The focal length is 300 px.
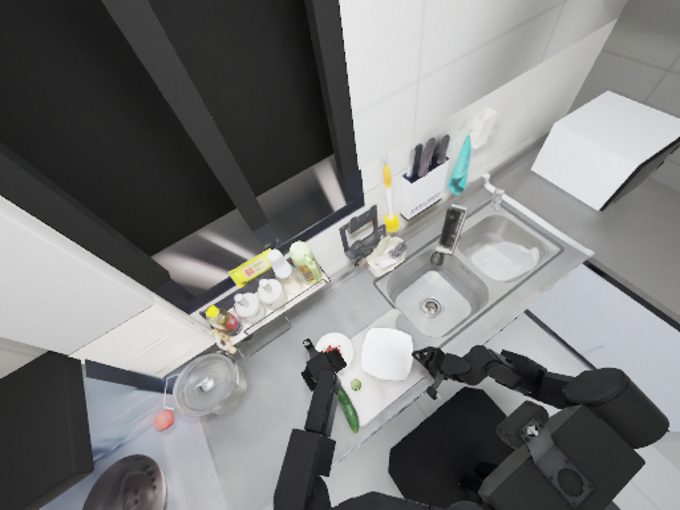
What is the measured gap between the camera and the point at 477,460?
1342mm

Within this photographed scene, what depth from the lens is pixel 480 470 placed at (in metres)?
1.24

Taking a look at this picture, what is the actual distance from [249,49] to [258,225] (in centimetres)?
47.0

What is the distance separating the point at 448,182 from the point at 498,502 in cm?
108.2

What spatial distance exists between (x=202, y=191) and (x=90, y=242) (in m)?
0.43

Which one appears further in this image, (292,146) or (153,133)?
(292,146)

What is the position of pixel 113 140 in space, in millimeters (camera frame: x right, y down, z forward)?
(-584, -296, 766)

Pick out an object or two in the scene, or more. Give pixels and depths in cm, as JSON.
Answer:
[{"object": "white kitchen appliance", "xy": [604, 154], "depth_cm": 115.8}, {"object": "white square plate", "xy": [381, 363], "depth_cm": 109.3}, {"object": "yellow seasoning packet", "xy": [247, 268], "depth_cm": 93.7}, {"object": "white cutting board", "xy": [365, 404], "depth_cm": 103.4}, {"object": "round lidded cookware", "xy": [213, 372], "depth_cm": 104.9}, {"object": "yellow-capped sauce bottle", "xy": [226, 323], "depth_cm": 90.1}]

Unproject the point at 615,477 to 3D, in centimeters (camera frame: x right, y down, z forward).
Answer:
(47.9, 38.7, 51.6)

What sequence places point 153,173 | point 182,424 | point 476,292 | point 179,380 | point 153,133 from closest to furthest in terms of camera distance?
point 153,133 < point 153,173 < point 179,380 < point 182,424 < point 476,292

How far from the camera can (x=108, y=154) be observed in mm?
781

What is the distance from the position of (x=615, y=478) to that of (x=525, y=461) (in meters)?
0.14

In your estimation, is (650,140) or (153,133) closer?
(153,133)

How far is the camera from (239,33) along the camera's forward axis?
76.4 cm

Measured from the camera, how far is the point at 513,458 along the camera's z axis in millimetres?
604

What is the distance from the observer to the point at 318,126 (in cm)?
108.6

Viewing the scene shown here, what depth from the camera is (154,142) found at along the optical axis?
2.701ft

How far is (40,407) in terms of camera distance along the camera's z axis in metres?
0.66
